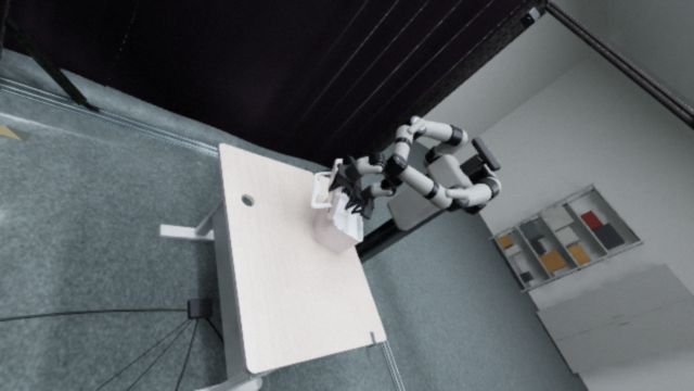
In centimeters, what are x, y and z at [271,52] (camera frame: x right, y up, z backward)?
(-46.5, 88.0, -188.8)

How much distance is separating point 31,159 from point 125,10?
0.82 meters

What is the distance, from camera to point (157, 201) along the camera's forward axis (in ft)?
5.02

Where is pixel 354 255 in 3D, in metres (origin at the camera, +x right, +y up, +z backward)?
(0.031, -0.264, -1.341)

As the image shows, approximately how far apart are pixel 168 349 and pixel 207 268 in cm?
38.9

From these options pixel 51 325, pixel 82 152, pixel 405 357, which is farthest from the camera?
pixel 405 357

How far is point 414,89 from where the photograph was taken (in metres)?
2.56

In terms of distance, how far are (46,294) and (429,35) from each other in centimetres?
250.5

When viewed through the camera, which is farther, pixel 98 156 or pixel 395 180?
pixel 98 156

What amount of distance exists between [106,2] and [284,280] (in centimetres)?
157.2

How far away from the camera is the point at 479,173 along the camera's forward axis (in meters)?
1.44

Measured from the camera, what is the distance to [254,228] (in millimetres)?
1033

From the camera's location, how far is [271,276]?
971 mm

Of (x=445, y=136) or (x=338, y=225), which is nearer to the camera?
(x=338, y=225)

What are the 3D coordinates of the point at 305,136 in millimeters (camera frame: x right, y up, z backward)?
(-342, 484, -2506)

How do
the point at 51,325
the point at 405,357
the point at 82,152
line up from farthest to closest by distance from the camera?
1. the point at 405,357
2. the point at 82,152
3. the point at 51,325

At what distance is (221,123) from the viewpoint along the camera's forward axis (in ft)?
7.00

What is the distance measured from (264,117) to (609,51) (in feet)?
6.72

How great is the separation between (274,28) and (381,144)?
1087mm

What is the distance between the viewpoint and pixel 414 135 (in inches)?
50.59

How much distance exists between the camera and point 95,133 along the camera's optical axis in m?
1.51

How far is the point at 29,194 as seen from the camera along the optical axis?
1.18 m

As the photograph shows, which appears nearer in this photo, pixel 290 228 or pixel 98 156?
pixel 290 228
